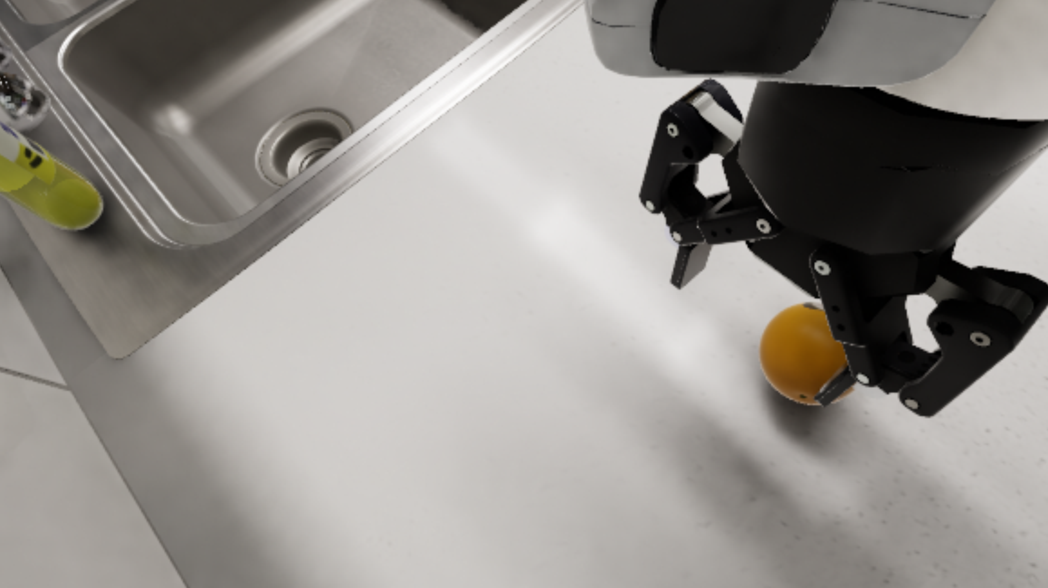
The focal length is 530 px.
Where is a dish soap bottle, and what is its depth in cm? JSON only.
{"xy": [80, 203], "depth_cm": 42.2}
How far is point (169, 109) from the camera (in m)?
0.651
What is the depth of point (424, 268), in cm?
40.0
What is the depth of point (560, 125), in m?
0.439
